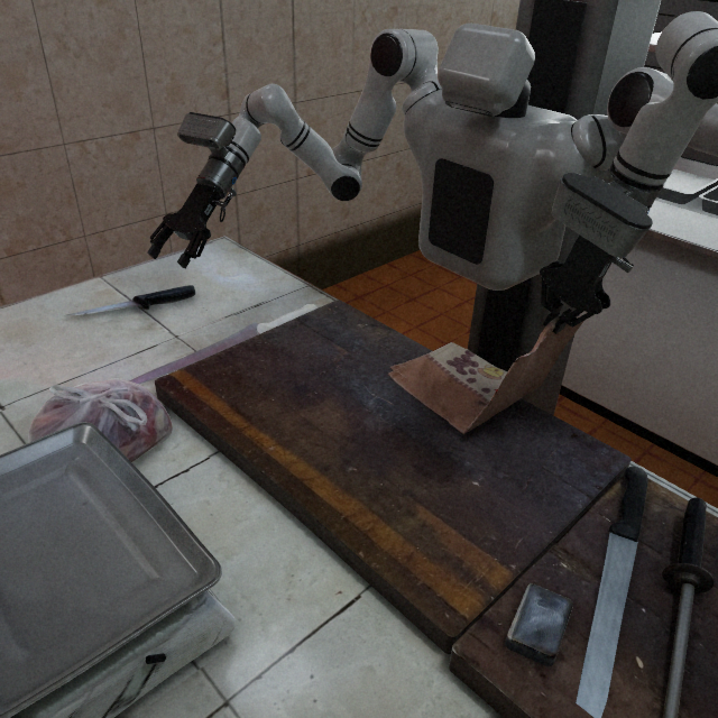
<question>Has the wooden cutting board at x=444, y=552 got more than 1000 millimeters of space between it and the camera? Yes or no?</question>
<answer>no</answer>
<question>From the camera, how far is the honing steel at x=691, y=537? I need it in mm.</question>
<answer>759</answer>
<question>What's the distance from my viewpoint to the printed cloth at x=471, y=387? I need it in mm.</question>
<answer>1037</answer>
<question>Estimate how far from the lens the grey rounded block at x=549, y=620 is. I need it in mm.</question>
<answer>681</answer>
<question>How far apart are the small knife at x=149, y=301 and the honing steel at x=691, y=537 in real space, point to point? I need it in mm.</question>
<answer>1016</answer>
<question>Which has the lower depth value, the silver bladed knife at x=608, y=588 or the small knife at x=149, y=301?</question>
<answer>silver bladed knife</answer>
